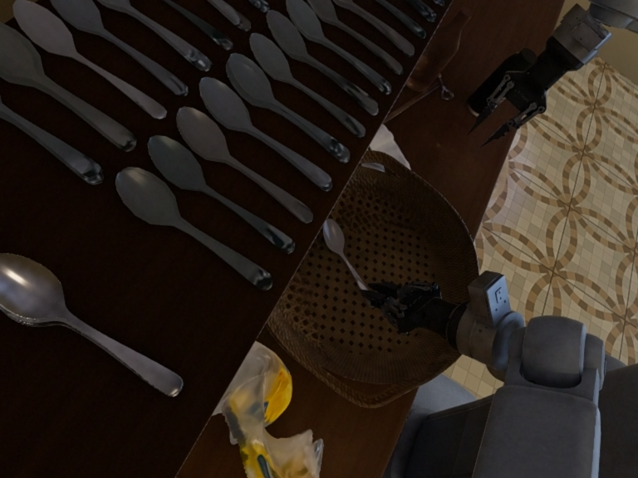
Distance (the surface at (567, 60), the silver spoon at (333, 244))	49.8 cm
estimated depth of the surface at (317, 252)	92.0 cm
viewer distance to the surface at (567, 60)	73.4 cm
